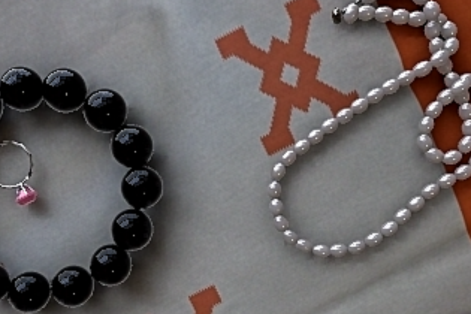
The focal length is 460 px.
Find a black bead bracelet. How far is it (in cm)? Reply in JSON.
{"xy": [65, 91], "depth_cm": 15.7}
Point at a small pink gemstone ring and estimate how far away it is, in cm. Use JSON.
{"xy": [27, 193], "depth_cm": 17.0}
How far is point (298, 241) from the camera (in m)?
0.18
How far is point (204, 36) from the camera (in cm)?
16.9
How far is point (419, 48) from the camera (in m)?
0.17
